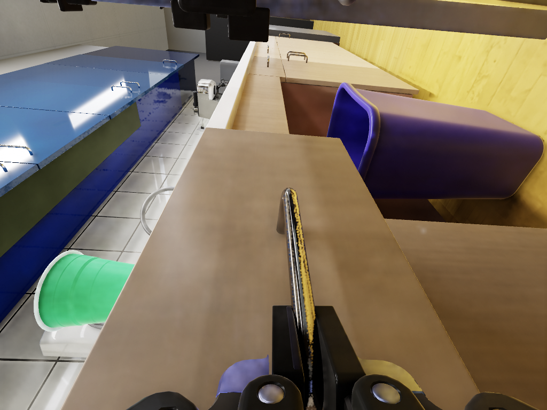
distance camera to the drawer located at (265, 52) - 65.4 in
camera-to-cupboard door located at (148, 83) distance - 65.7 in
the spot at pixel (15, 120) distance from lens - 41.7 in
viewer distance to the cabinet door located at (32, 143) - 36.3 in
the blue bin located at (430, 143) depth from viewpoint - 26.0 in
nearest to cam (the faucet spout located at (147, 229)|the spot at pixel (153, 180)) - the faucet spout located at (147, 229)
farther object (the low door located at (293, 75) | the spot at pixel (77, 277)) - the low door located at (293, 75)
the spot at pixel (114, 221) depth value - 46.7 in
